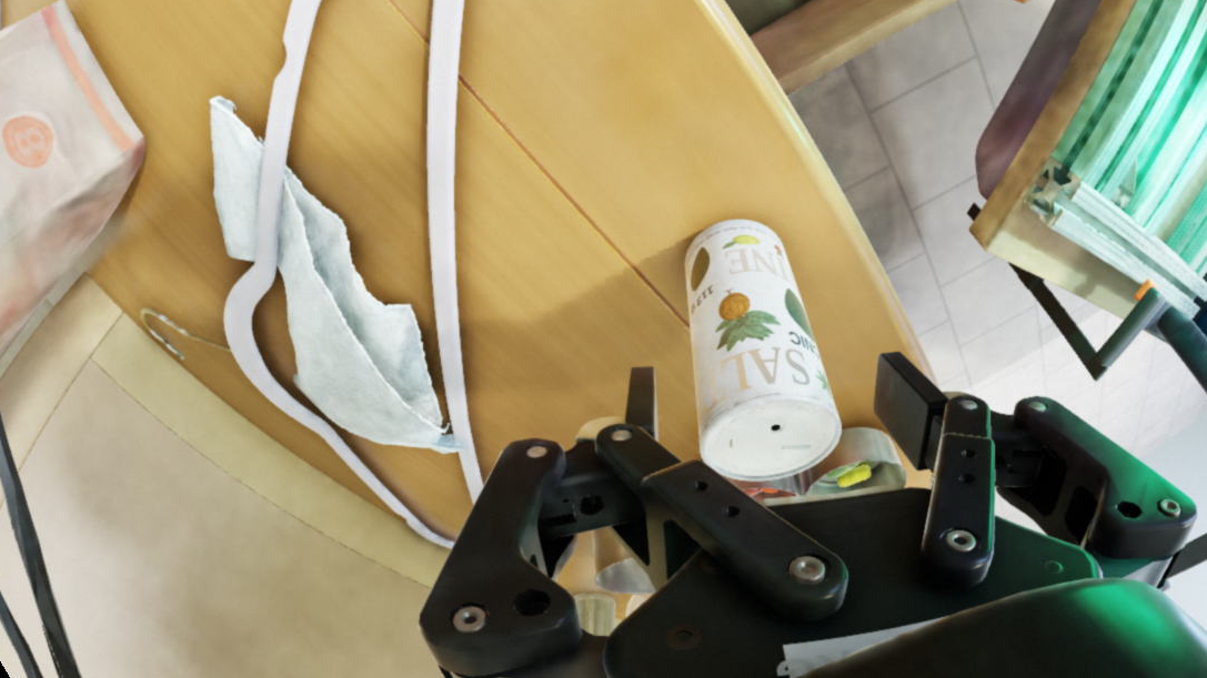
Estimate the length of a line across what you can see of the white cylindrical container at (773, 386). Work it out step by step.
True span ≈ 3.9 cm
Opposite edges: (693, 354), (815, 344)
Span in the image = √((815 - 693)² + (354 - 344)²) = 122 px
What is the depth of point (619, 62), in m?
0.172
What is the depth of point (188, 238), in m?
0.197
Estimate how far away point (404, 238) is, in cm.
20.8
